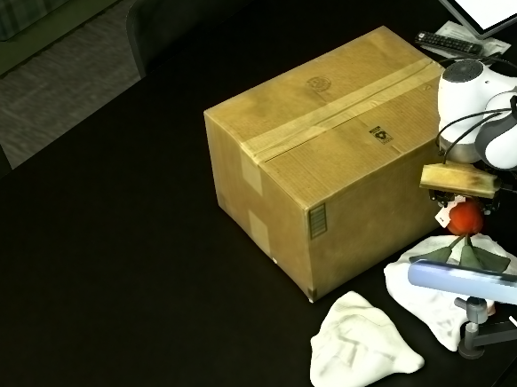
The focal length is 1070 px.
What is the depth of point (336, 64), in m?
2.247
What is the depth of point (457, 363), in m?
2.026
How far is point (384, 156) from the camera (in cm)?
204.5
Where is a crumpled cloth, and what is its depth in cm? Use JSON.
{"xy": [336, 367], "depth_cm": 198.2}
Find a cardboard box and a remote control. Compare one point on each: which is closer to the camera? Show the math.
Cardboard box: at (340, 208), depth ≈ 201.8 cm
Remote control: at (428, 40), depth ≈ 271.4 cm
Compare the depths: 201.8 < 271.4
Closer: cardboard box
